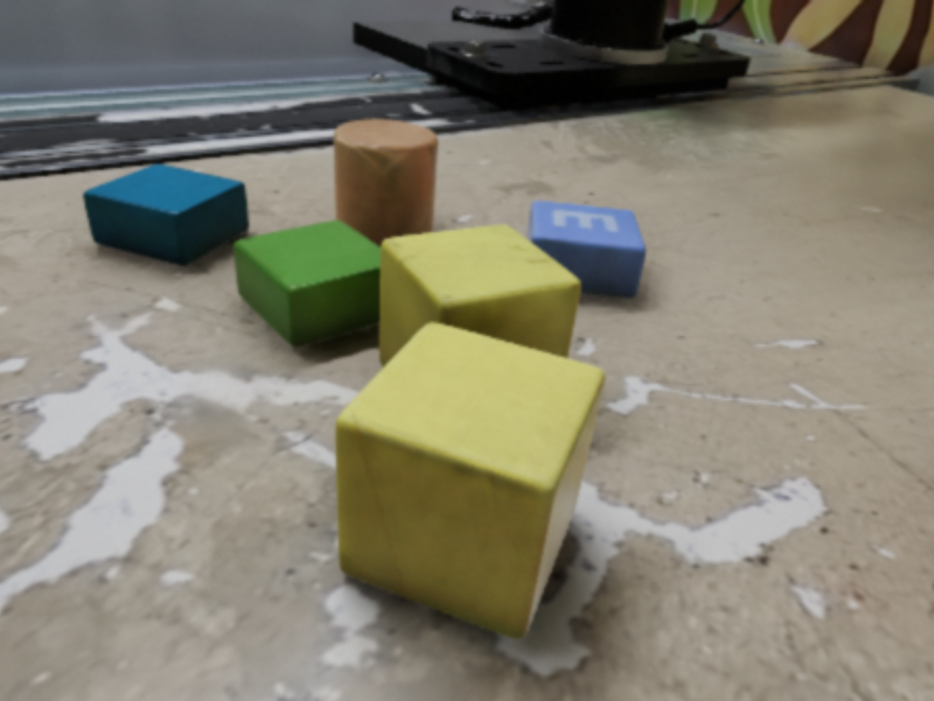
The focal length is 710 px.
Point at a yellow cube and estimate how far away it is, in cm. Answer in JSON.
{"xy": [474, 457], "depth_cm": 8.7}
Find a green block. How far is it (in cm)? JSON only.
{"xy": [293, 264], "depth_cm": 15.9}
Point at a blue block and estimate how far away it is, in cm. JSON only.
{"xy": [160, 231], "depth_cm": 18.1}
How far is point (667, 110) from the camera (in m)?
0.386
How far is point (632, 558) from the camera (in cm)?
11.6
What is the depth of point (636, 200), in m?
0.261
